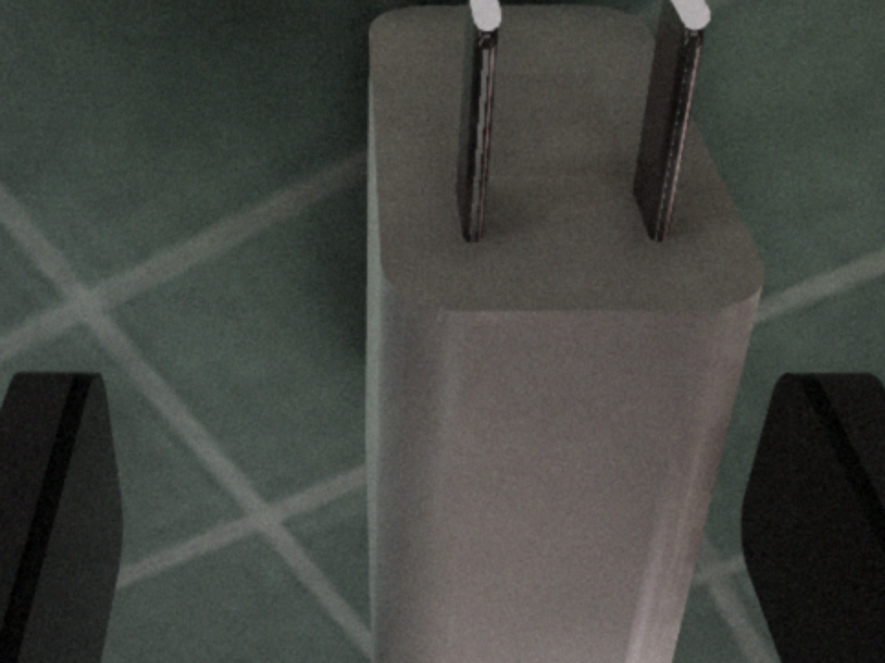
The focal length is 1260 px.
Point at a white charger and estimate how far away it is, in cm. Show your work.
Pixel: (588, 485)
Opposite edges: (365, 369), (741, 369)
Size in pixels = 741 - 365 = 376 px
True size: about 2.7 cm
Depth = focal length * true size / size in pixels = 1260 * 2.7 / 376 = 9.0 cm
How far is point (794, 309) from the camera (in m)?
0.143
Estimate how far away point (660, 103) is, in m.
0.082
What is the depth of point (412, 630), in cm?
9.9
